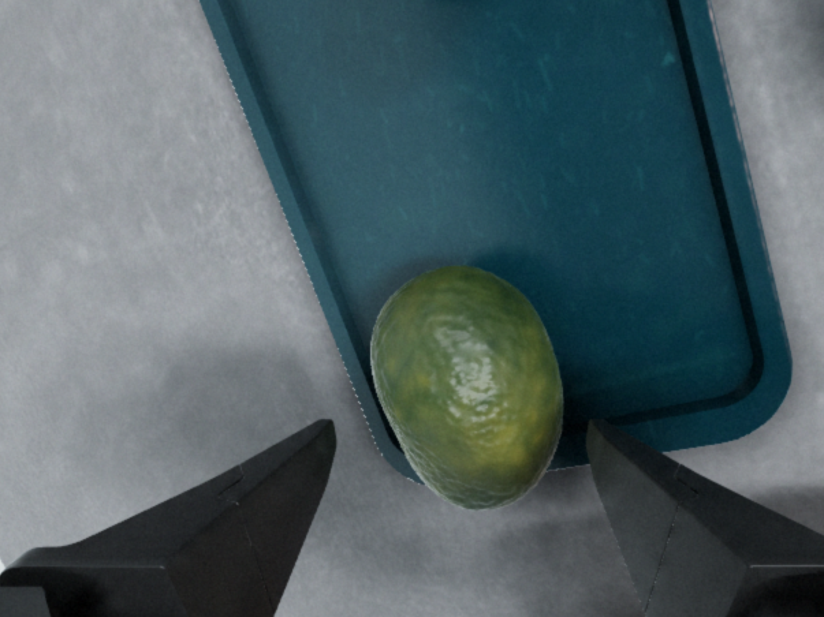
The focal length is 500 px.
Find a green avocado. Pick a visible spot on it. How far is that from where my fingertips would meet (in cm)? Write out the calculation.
Where the fingertips would meet: at (461, 429), depth: about 15.3 cm
Green avocado: at (427, 352), depth: about 14.0 cm
Ahead = object depth - fingertip depth = 14.0 - 15.3 = -1.3 cm
Right of the fingertips: about -1.0 cm
Down from the fingertips: about -2.3 cm
Straight-line distance = sqrt(ahead^2 + right^2 + down^2) = sqrt((-1.3)^2 + (-1.0)^2 + (-2.3)^2) = 2.8 cm
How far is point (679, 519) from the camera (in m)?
0.099
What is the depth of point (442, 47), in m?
0.173
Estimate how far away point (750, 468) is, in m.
0.187
